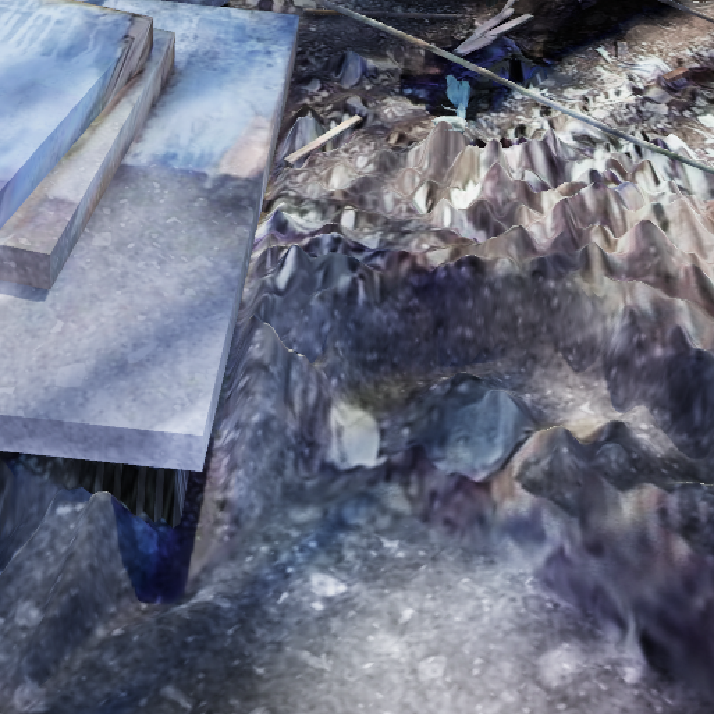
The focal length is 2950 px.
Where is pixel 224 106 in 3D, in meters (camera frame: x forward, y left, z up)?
(4.224, 0.190, 0.359)

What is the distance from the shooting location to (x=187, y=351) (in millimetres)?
3744

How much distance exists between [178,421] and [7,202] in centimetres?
42.5

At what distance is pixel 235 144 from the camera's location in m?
4.145

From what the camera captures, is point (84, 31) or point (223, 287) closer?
point (223, 287)

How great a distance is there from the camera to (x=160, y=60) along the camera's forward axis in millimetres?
4214

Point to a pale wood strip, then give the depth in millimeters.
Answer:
(475, 42), 4556 millimeters

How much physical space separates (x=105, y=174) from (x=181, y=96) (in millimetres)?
276

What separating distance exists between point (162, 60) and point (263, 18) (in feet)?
0.868

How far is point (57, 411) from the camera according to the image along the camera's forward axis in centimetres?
363.1

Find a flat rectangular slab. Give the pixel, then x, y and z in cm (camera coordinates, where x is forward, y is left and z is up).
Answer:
[57, 215], at (387.5, 39.3, 18.6)

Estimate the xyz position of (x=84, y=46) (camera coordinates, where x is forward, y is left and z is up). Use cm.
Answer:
(411.3, 38.1, 43.3)

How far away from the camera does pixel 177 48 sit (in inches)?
171.22

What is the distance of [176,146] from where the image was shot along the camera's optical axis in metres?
4.131

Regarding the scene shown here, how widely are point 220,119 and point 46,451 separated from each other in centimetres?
73.8

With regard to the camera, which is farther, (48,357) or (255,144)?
(255,144)

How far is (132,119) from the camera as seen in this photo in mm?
4112

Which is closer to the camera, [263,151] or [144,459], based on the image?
[144,459]

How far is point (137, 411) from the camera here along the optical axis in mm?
3639
